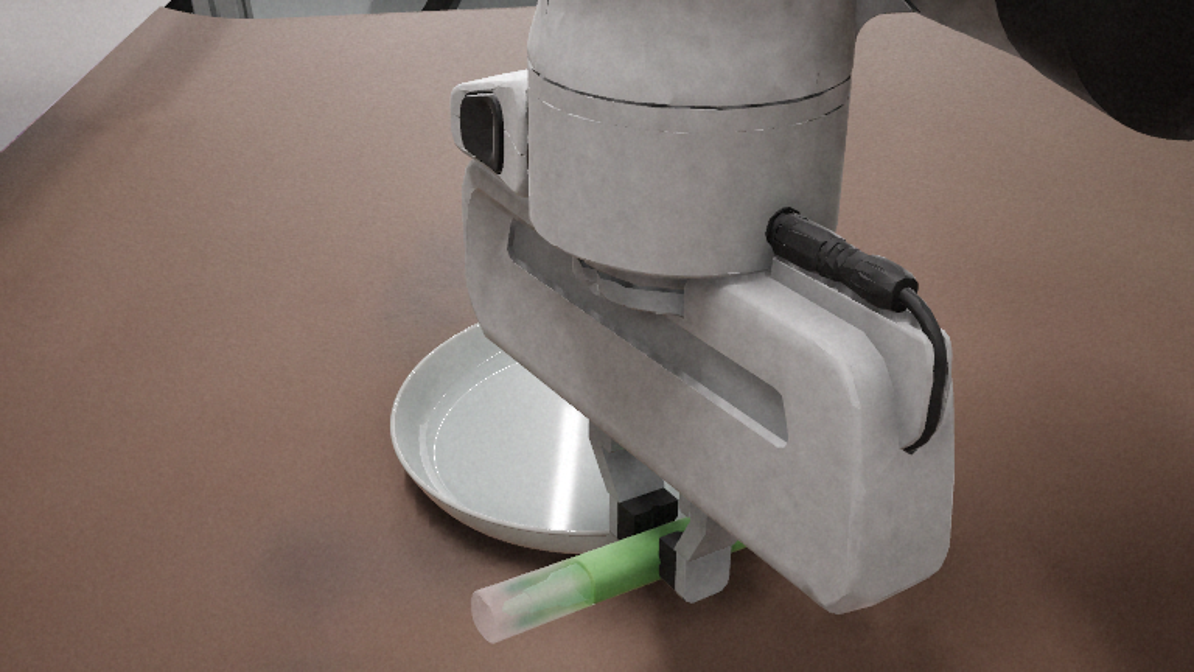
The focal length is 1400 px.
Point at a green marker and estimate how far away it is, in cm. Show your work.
Position in the image: (641, 549)
Endpoints: (632, 535), (650, 583)
Size in the image = √((650 − 632)² + (583 − 535)²) = 51 px
Real size ≈ 1.6 cm
Depth = focal length × real size ÷ size in the image = 1400 × 1.6 ÷ 51 = 43.9 cm
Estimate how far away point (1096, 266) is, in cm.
70.9
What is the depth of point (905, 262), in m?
0.73
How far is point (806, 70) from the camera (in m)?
0.35
